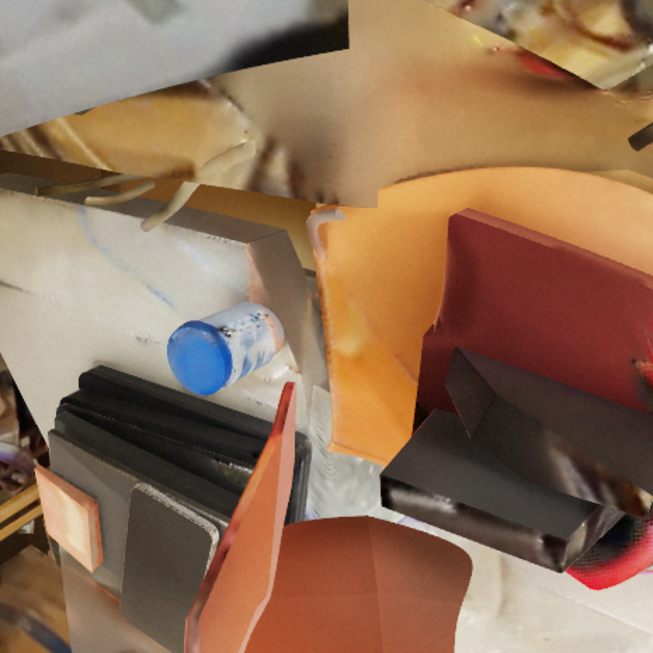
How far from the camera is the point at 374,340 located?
38.6 centimetres

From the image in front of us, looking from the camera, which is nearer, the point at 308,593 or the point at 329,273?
the point at 308,593

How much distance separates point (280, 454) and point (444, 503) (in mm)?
105

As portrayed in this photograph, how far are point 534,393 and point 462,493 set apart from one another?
0.05 m

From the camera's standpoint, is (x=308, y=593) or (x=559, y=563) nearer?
(x=559, y=563)

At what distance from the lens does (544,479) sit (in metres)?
0.25

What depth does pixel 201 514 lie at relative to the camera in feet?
1.43

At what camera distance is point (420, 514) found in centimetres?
25.6

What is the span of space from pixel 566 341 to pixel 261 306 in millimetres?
237

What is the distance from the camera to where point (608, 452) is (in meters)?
0.24

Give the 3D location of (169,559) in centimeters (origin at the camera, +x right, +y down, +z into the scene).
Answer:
(-11.0, 16.6, 45.4)

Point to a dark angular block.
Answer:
(555, 424)

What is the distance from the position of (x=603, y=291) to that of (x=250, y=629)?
0.655 feet

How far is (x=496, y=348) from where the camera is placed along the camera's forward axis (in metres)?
0.29

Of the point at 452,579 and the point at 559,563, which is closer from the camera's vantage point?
the point at 559,563

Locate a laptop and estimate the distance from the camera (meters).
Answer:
[218, 452], 0.475 meters

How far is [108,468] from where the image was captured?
46.5 centimetres

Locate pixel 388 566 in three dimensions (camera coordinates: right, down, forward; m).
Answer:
(0.028, 0.101, 0.275)

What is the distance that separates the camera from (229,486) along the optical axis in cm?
46.3
